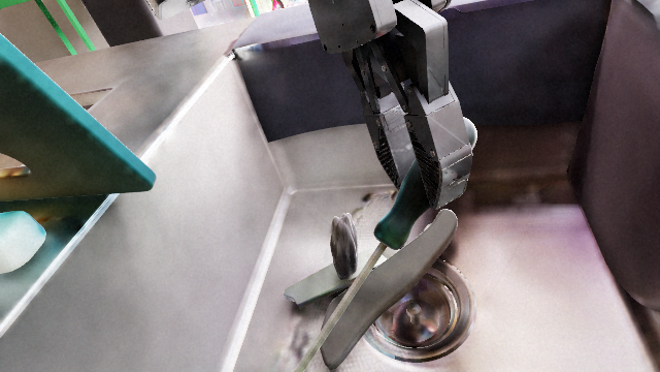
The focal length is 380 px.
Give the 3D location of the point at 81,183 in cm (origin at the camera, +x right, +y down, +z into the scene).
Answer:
(-14.9, -0.2, 22.9)

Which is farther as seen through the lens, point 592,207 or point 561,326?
point 592,207

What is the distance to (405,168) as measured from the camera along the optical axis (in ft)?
0.950

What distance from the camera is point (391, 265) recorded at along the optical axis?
1.154 feet

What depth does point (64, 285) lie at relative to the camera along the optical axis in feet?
0.680

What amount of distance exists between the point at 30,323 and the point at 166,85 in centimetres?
24.1

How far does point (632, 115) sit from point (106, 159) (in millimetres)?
343

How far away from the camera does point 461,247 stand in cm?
37.9

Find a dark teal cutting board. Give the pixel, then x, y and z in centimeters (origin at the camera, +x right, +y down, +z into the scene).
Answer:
[77, 142], at (-12.7, -2.2, 19.3)

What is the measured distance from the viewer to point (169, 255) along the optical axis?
28.7 centimetres

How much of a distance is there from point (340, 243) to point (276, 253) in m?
0.131

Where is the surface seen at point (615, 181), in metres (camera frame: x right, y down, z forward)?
(0.225, -0.004, 0.302)

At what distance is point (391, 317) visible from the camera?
374 millimetres

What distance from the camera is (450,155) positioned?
0.773 feet

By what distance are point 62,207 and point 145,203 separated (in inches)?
1.89

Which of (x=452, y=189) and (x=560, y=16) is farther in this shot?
(x=560, y=16)

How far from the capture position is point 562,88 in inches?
13.91

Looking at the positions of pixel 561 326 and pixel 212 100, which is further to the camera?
pixel 212 100
